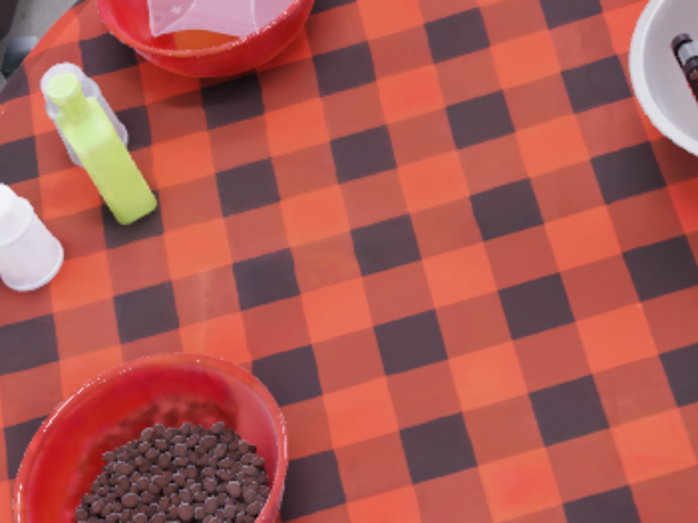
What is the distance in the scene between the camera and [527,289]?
1.184 metres

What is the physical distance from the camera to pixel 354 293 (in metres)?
1.217

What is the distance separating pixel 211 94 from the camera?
1.352 metres

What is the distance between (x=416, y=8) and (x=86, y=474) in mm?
411

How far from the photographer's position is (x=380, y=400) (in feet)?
3.815

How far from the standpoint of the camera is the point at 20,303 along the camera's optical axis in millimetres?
1282

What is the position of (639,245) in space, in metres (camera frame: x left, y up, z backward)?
(-0.179, 0.010, -1.182)

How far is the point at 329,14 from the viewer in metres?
1.370

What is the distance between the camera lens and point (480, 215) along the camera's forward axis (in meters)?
1.228

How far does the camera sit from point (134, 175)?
127.1 cm

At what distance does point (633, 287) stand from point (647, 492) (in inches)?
5.66

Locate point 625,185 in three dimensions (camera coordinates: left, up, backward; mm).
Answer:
(-174, 48, -1213)
